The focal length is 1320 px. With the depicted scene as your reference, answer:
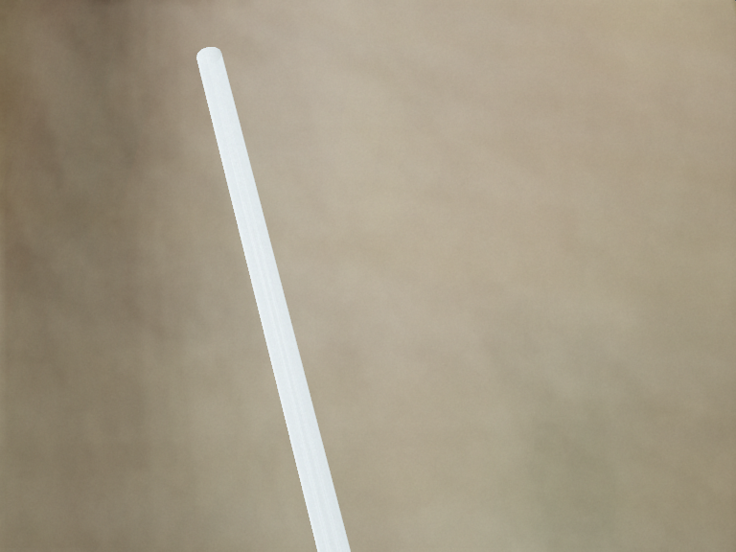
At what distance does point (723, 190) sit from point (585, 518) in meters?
0.106

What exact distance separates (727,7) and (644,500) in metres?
0.166

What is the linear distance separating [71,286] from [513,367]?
0.312 ft

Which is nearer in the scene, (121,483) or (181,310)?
(121,483)

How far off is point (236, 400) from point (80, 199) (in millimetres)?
57

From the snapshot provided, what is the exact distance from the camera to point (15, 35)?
302 mm

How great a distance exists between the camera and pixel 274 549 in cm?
24.7

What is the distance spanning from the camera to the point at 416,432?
10.60 inches

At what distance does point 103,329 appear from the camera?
264mm

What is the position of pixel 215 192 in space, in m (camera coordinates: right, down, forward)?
(-0.034, -0.019, 0.291)

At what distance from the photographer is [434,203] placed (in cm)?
30.5

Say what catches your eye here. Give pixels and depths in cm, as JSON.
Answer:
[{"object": "drinking straw", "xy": [212, 58], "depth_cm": 30.5}]

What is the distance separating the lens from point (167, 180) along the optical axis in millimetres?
289

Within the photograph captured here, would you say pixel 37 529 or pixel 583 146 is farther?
pixel 583 146

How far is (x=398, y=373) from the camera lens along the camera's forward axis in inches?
10.87

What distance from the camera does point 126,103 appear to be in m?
0.299

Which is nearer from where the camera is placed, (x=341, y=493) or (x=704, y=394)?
(x=341, y=493)

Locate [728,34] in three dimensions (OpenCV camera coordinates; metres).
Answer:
(0.101, -0.068, 0.368)
